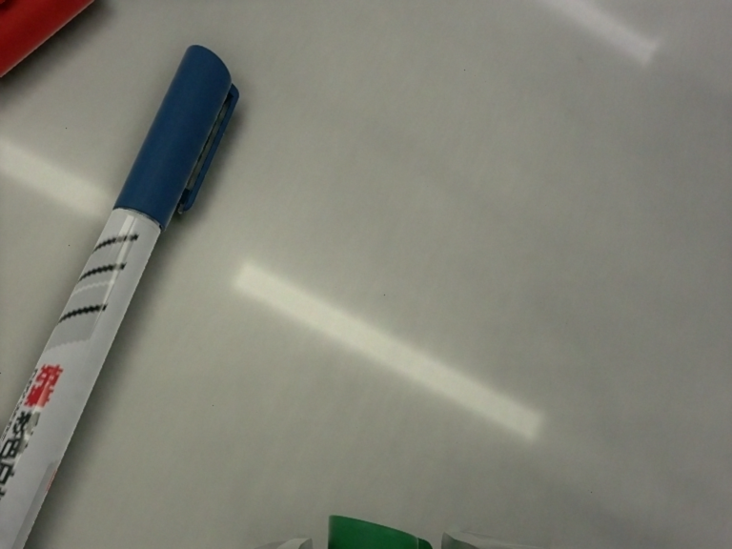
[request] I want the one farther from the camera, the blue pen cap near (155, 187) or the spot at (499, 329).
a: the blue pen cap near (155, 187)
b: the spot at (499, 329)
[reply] b
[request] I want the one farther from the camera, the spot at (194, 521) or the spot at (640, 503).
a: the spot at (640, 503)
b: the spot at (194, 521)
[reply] a
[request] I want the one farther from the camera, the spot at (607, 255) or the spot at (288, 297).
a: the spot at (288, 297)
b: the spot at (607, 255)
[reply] b
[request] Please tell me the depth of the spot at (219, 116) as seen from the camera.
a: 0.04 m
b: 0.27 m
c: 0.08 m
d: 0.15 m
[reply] d
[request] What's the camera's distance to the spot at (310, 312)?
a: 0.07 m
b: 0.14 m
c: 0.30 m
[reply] b
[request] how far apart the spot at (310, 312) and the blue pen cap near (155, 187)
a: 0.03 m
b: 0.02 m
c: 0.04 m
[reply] c
